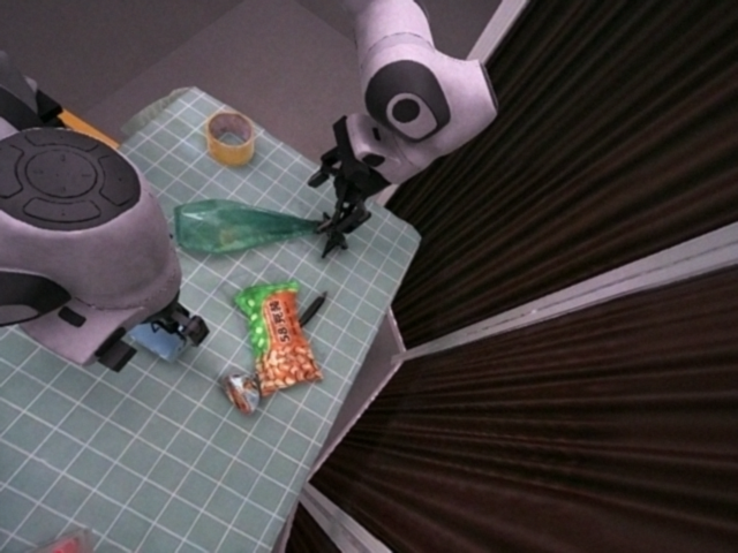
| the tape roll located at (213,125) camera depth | 29 inches |
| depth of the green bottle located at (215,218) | 24 inches |
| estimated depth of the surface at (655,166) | 22 inches |
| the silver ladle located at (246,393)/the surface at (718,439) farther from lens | The silver ladle located at (246,393) |
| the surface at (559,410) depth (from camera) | 20 inches |
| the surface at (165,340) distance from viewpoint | 21 inches |
